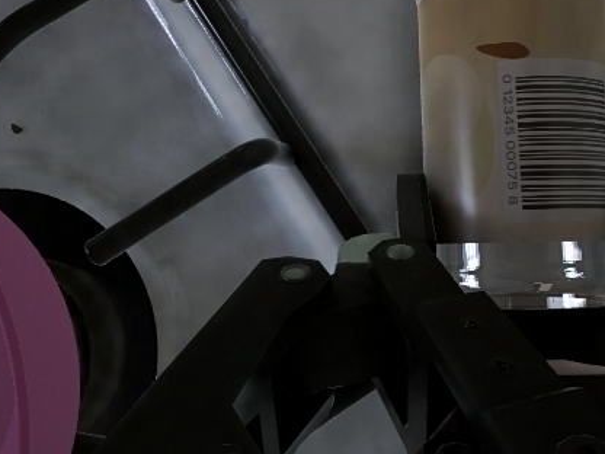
Tell me the distance from the viewpoint to the spot at 45,112. 22.0 cm
What's the camera depth reading for the spot at 320,435? 20.8 cm
Please verify whether the lens is less than 6.2 cm from the spice container at 498,37. (Y/N) N
Which sits closer to the camera, the spot at 594,195 or the spot at 365,25, in this frame? the spot at 594,195
Estimate the distance between the camera and the spot at 339,64. 18.5 cm
Which one is farther, camera-wise: the spot at 112,115 or the spot at 374,136? the spot at 112,115
What's the spatial distance between the spot at 112,115 and the spice container at 498,37? 12.9 cm
